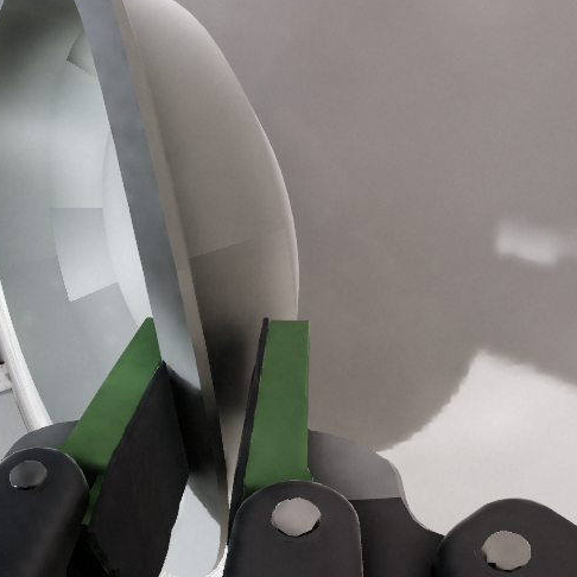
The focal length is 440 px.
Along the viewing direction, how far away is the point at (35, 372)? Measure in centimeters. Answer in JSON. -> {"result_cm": 20.3}
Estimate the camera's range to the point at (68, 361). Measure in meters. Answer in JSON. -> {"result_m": 0.212}
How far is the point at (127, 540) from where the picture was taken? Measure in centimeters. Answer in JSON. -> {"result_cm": 4.4}
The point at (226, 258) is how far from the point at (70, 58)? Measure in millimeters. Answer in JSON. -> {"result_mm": 150}
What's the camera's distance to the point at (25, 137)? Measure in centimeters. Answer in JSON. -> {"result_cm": 18.3}
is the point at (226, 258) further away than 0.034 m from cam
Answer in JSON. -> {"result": true}
